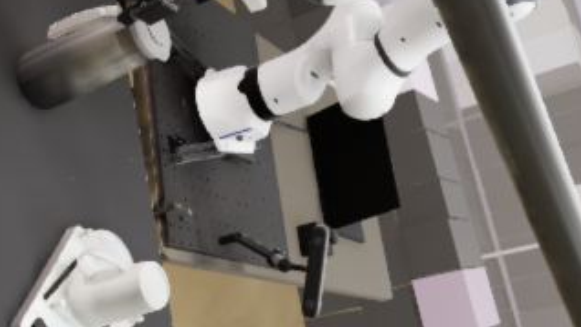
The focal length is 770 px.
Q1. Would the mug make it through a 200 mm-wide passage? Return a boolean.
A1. true

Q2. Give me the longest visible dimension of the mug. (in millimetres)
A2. ~142 mm

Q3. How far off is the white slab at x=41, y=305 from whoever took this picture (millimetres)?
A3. ~1065 mm

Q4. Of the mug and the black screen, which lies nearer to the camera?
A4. the mug

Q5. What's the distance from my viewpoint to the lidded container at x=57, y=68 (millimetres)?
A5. ~1143 mm

